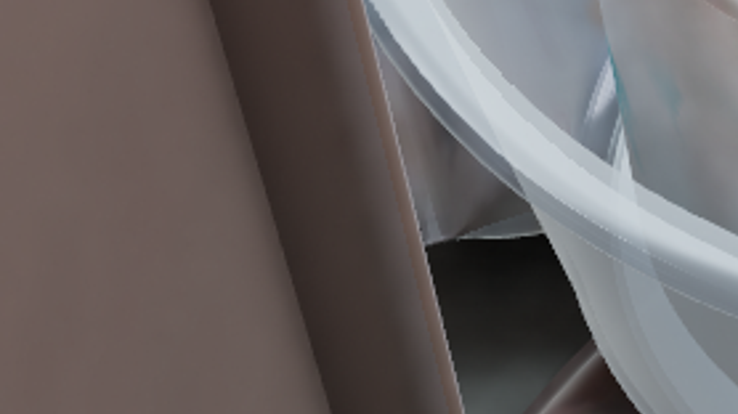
Between the point at x=444, y=160 and the point at x=208, y=99, the lens is nearest to the point at x=208, y=99.
The scene depth at the point at x=123, y=248 is 28 centimetres.
The image puts the point at x=1, y=78 at a depth of 26 centimetres.
From the viewpoint of this photo, the point at x=136, y=362 is 28 centimetres away.
